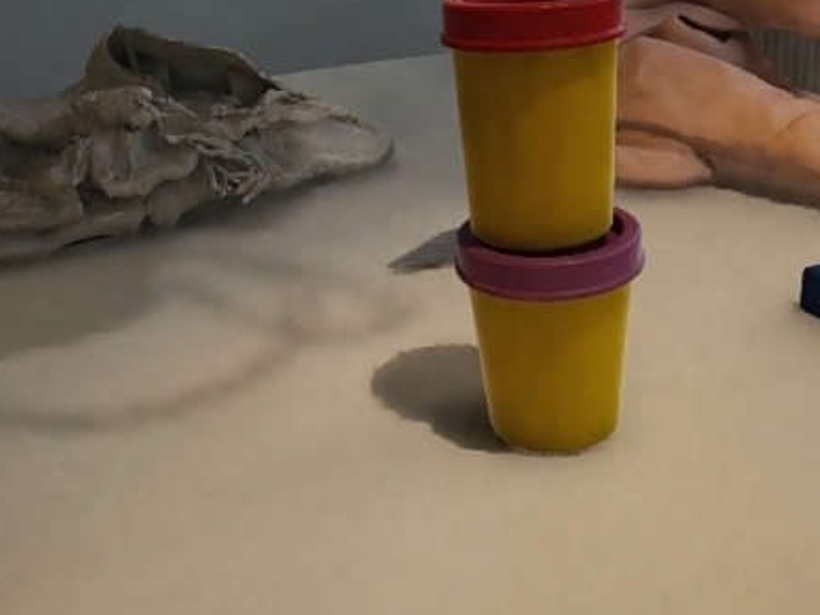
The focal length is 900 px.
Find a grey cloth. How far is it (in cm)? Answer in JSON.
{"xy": [119, 123], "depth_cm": 39.7}
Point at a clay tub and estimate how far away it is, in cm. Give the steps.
Pixel: (532, 132)
Endpoints: (459, 115), (615, 115)
Span in pixels = 615 - 459 = 156 px
Real span ~ 3.7 cm
Depth = focal length * real span / span in pixels = 900 * 3.7 / 156 = 21.3 cm
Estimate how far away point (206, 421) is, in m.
0.27
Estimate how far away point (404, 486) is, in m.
0.23
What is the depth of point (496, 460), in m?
0.24
